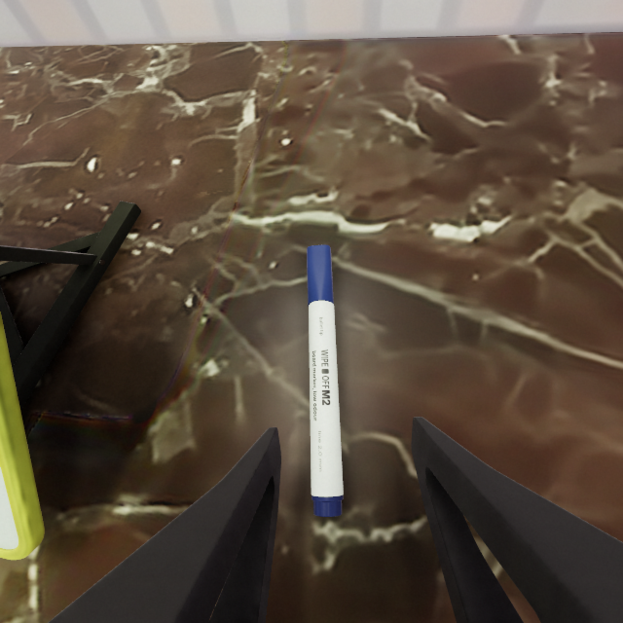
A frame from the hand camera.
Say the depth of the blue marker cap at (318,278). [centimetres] 19.2 cm
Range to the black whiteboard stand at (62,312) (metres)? 0.202 m
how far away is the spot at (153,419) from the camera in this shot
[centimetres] 18.1 cm
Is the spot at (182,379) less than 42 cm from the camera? Yep
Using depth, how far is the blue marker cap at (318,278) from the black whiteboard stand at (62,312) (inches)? 6.5 in
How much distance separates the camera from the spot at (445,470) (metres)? 0.076 m
